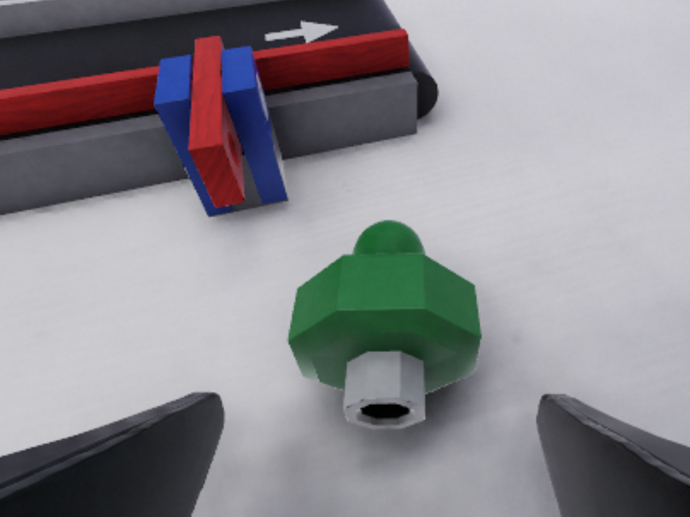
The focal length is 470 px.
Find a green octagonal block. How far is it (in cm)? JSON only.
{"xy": [397, 326], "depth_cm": 11.1}
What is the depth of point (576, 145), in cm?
22.9
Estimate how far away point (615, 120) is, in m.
0.243
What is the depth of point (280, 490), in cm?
12.8
